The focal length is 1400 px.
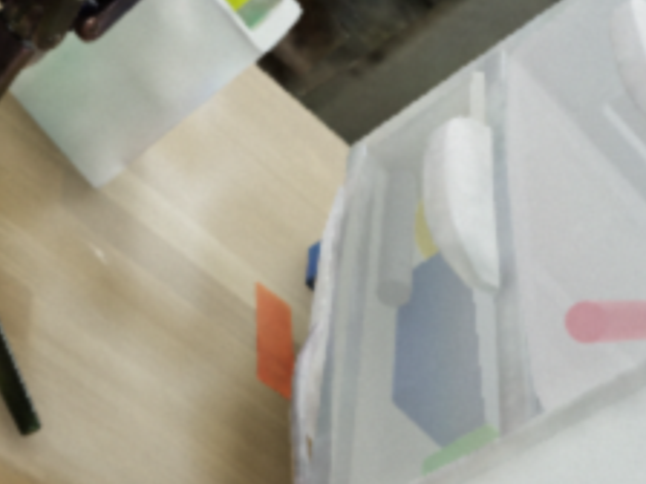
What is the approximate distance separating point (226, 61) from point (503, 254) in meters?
0.129

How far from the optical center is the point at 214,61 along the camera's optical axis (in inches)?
21.03

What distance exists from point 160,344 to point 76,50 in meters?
0.121

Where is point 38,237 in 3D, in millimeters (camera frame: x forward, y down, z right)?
(520, -2, -107)

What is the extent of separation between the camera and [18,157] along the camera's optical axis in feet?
1.770

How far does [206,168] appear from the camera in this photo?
2.159ft

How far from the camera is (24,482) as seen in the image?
440 mm

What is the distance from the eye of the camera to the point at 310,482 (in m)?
0.465

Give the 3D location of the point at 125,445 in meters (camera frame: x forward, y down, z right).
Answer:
(0.493, 0.072, -0.070)

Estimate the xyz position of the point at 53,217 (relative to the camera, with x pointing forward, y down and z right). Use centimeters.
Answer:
(53.5, -1.0, -10.4)

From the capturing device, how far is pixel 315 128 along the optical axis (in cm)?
78.7

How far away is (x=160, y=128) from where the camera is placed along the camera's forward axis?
550 millimetres

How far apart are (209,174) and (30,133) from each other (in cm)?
12.1

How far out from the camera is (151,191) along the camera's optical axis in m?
0.606

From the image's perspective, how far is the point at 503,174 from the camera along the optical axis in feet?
1.746
